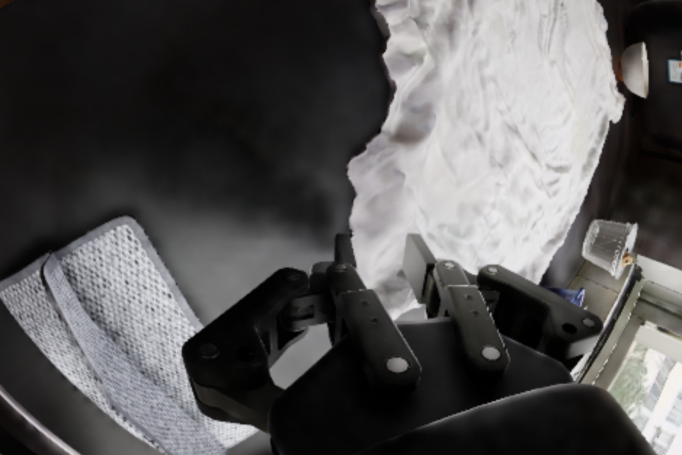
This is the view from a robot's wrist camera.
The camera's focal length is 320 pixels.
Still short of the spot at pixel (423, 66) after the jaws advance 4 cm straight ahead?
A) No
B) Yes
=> A)
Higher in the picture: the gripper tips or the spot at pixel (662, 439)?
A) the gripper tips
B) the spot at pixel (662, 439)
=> A)
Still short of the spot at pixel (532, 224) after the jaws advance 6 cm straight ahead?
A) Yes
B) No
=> A)
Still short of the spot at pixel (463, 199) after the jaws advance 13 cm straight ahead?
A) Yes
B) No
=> B)
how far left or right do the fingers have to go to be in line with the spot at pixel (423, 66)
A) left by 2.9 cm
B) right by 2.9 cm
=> B)
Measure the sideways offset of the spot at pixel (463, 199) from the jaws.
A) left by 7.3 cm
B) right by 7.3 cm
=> B)
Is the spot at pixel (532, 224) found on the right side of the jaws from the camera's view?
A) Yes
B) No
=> A)
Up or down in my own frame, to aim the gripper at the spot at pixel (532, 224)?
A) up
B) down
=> B)
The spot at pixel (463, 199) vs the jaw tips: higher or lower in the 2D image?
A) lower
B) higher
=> B)
